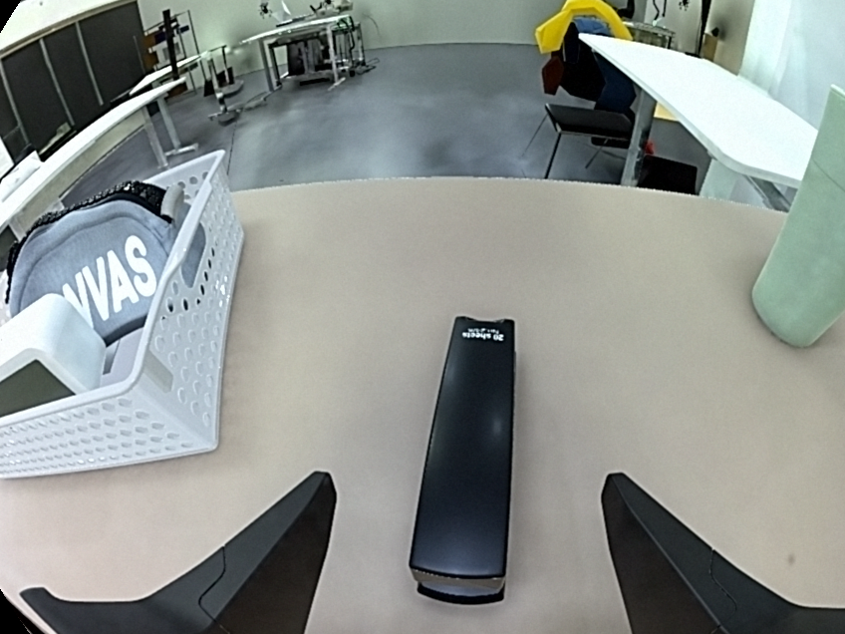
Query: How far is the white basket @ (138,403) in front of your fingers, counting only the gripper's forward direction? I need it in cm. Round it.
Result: Roughly 2 cm ahead of the tips.
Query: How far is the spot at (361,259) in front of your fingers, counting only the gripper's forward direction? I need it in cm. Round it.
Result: Roughly 18 cm ahead of the tips.
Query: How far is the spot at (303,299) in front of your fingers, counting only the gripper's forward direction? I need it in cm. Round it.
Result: Roughly 15 cm ahead of the tips.
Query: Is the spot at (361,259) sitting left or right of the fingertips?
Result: Looks like left.
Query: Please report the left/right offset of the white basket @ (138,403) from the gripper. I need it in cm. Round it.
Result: It comes to 14 cm to the left.
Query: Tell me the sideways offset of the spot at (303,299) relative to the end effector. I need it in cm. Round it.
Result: 11 cm to the left, approximately.
